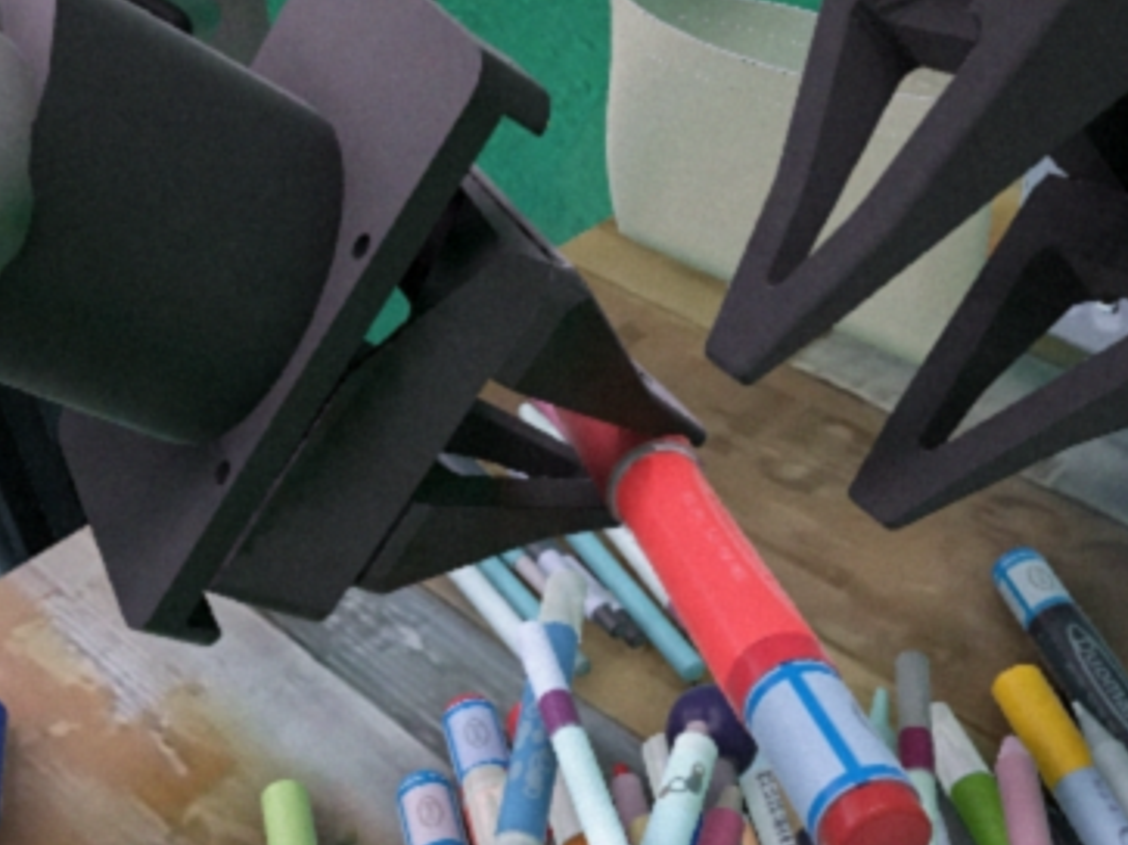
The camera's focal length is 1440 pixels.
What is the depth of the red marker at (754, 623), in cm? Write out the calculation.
True span ≈ 1.7 cm
Edges: (702, 658), (791, 600)
Apparent span = √((791 - 702)² + (658 - 600)²) = 106 px
Depth = focal length · true span / apparent span = 1440 · 1.7 / 106 = 23.1 cm
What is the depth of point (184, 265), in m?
0.19
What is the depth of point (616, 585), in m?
0.45
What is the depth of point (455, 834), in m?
0.38
